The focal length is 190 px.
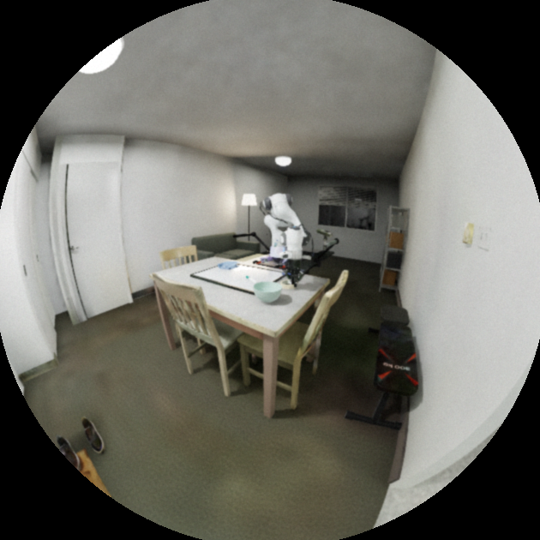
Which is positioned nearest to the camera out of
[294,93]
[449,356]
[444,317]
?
[449,356]

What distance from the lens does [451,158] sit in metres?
0.695

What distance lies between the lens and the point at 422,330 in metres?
1.140

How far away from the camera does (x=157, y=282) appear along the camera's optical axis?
0.978 metres

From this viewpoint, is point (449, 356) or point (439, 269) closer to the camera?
point (449, 356)

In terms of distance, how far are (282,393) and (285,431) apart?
0.321 m

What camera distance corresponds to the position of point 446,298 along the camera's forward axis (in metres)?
0.818

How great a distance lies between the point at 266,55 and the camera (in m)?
0.764

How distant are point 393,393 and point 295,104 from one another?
8.582 feet

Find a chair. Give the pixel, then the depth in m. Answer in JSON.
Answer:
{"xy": [288, 357], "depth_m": 0.973}

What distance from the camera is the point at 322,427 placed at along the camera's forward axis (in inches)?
34.87

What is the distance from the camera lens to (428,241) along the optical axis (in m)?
1.381

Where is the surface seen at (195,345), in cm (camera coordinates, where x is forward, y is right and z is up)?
(167.3, -73.4, -73.2)

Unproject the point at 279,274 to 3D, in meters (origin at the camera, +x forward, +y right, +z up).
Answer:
(1.363, 0.064, -0.034)

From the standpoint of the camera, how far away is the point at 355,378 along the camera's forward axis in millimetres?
1273

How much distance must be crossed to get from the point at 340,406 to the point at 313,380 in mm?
326

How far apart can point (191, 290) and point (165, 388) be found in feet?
3.169

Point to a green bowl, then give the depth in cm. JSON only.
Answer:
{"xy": [265, 288], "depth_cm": 105.0}

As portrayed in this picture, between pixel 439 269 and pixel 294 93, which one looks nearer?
pixel 439 269
